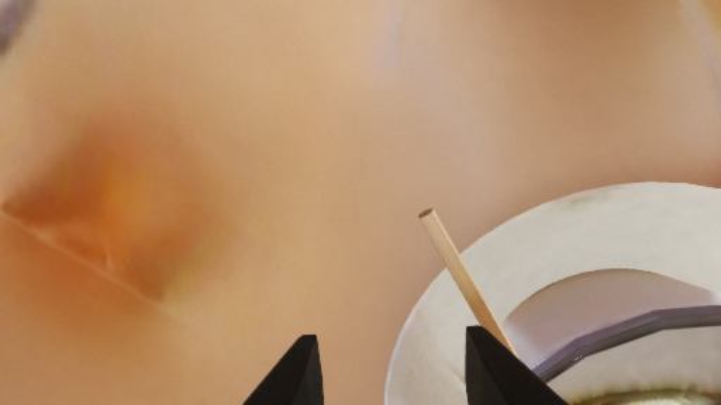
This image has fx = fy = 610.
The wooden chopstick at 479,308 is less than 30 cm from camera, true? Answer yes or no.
Yes
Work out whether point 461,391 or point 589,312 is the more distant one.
Point 461,391
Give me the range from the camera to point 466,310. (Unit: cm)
22.4 cm
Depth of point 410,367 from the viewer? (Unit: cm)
21.9 cm
